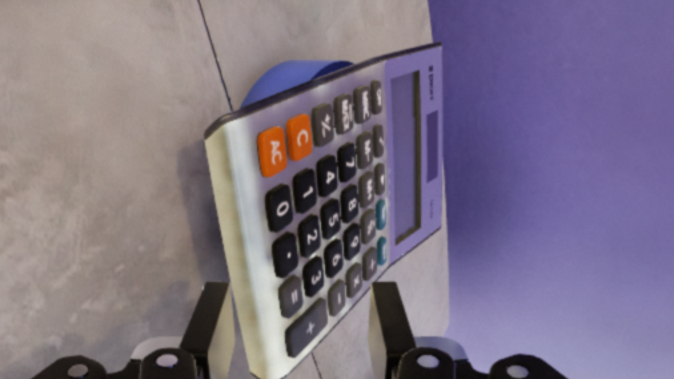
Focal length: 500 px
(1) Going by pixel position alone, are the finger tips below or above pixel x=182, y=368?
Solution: above
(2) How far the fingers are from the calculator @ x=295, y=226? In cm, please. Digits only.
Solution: 3.2
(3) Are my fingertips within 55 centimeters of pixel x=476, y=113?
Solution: yep
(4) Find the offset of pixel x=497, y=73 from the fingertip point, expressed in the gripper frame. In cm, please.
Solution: 15.5 to the right, 5.9 up and 26.2 forward
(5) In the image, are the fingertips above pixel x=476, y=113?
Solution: nope
